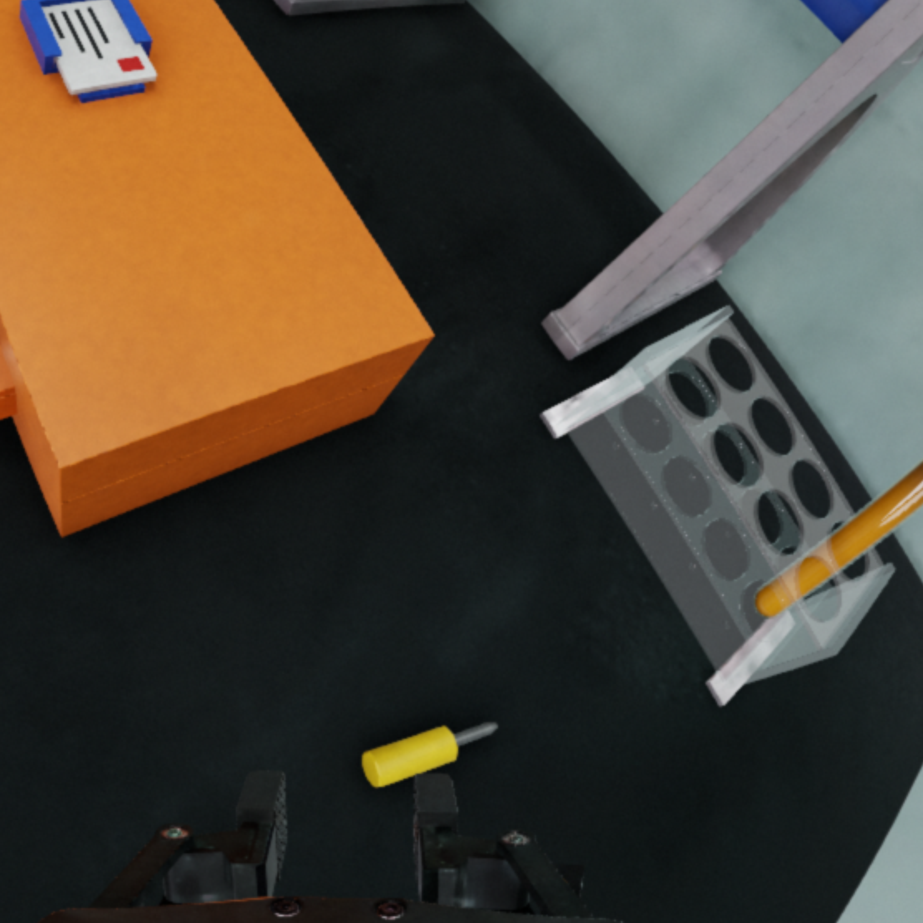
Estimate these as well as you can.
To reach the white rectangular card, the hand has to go left.
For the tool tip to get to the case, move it 7.9 centimetres to the left, 10.7 centimetres up and 9.1 centimetres forward.
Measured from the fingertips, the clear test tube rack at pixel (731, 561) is 28.2 centimetres away.
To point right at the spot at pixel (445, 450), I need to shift 3.7 centimetres to the right and 6.5 centimetres up.
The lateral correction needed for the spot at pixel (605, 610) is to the right.
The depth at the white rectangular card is 29.3 centimetres.
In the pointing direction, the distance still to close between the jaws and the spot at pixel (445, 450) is 19.9 centimetres.
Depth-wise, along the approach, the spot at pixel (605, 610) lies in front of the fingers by 18.9 centimetres.
